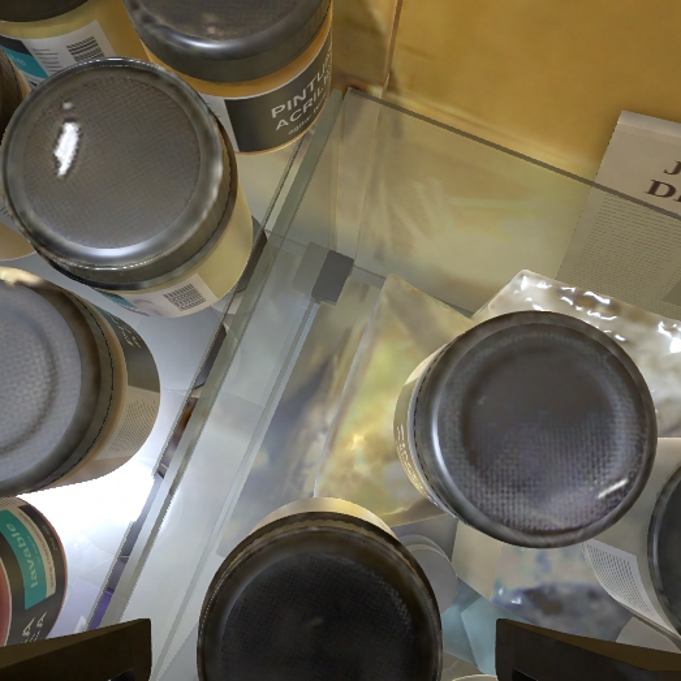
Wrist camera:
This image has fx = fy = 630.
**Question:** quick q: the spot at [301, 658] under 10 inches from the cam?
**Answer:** yes

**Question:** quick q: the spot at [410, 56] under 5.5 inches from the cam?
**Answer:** no

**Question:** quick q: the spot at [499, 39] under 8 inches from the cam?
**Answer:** no

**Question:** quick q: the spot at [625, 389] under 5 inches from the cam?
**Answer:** no

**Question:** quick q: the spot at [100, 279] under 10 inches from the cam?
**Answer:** yes

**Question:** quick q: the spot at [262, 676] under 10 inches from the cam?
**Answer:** yes

